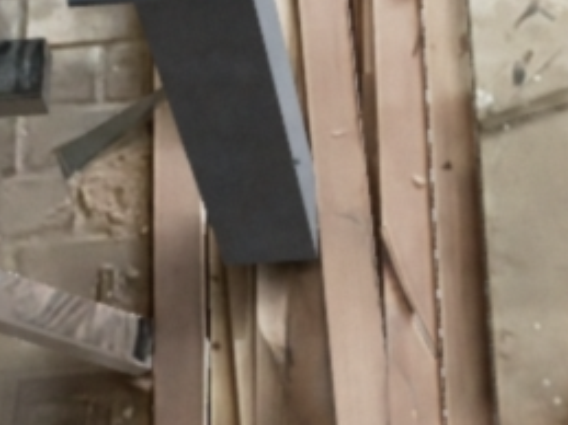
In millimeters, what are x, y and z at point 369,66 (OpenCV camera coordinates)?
(127, -217, 2816)

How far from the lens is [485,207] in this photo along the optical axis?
2.577m

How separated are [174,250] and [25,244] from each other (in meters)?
0.225

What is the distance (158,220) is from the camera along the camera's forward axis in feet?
8.986

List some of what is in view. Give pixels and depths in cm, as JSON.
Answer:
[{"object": "wooden strip", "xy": [455, 277], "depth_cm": 259.3}]

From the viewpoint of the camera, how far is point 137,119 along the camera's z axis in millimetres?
2817

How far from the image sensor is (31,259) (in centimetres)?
276.1

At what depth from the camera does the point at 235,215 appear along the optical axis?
2.525 metres

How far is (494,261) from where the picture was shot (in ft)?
8.324

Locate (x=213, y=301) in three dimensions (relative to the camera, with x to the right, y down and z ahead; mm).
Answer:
(-97, 124, 2666)

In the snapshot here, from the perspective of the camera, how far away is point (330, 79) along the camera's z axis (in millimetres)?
2778

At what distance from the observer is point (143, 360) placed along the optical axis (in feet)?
8.624
